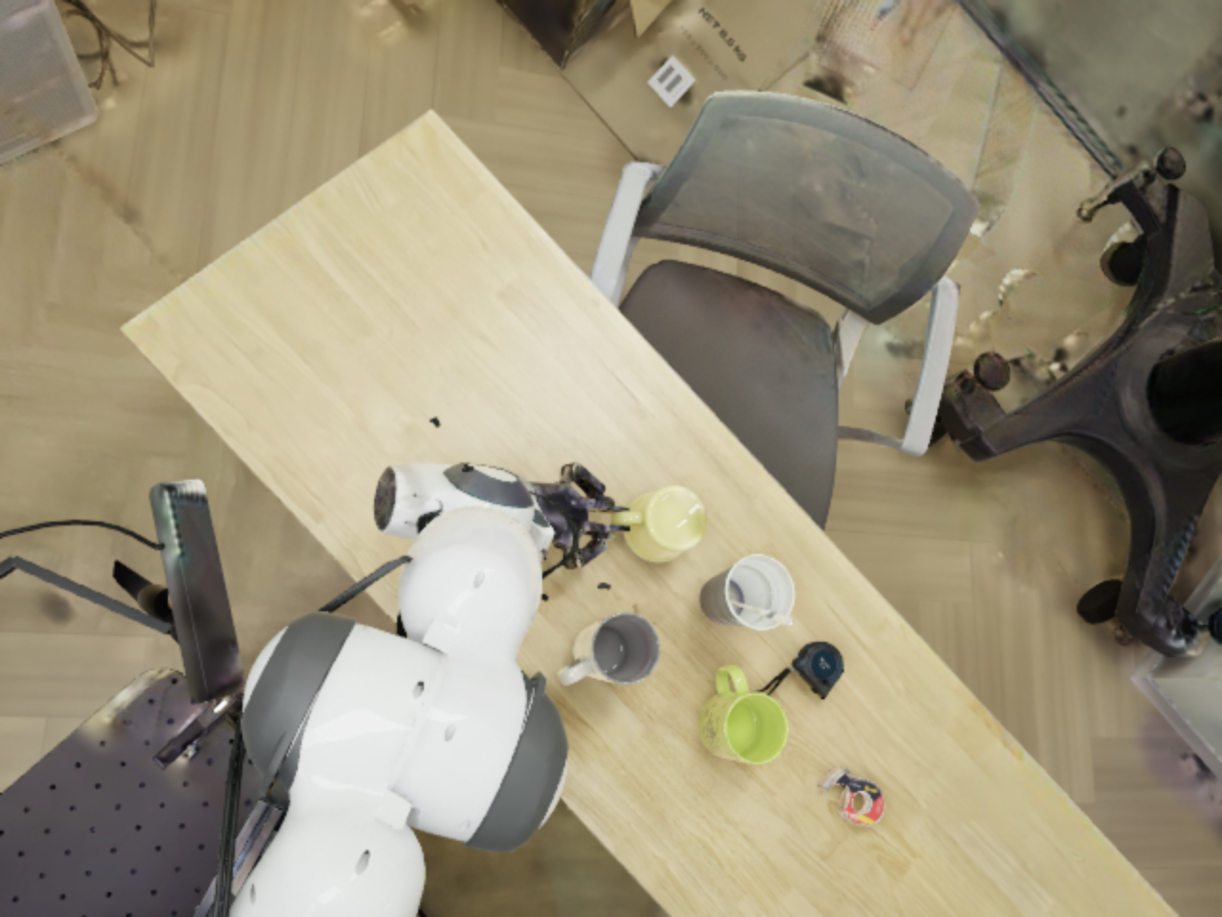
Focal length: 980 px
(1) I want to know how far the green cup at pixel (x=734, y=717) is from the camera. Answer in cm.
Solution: Approximately 129cm.
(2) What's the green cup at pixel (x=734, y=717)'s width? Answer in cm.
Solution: Approximately 11cm.
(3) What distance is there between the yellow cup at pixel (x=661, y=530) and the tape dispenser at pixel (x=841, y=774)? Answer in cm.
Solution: Approximately 41cm.
